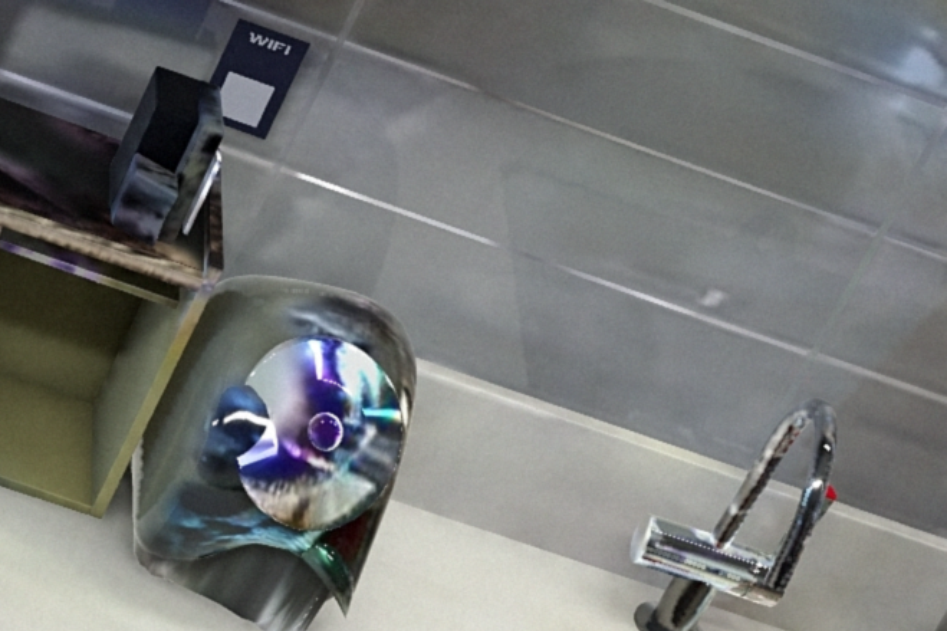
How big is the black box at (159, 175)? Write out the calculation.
Real size ≈ 11.1 cm
Opposite edges: (132, 235), (204, 80)
Apparent size = √((204 − 132)² + (235 − 80)²) = 171 px
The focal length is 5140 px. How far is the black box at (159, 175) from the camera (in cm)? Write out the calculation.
Distance from the camera = focal length × real size ÷ apparent size = 5140 × 11.1 ÷ 171 = 333.6 cm
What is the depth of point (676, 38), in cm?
329.4
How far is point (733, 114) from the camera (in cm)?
332.7
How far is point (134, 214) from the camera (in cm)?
320.0
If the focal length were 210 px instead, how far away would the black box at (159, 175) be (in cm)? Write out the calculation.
Distance from the camera = focal length × real size ÷ apparent size = 210 × 11.1 ÷ 171 = 13.6 cm
